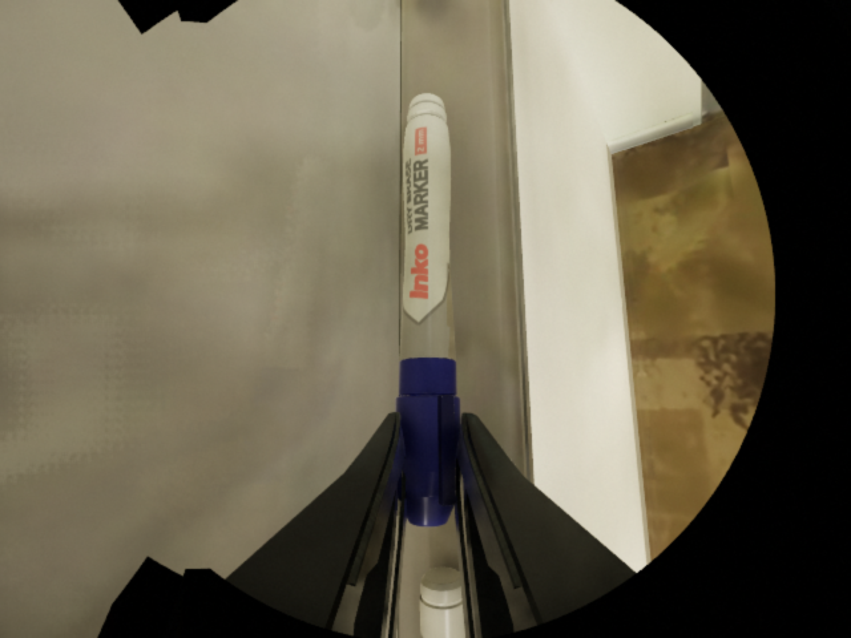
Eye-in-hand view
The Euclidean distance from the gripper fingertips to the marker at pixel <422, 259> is 5.1 centimetres.
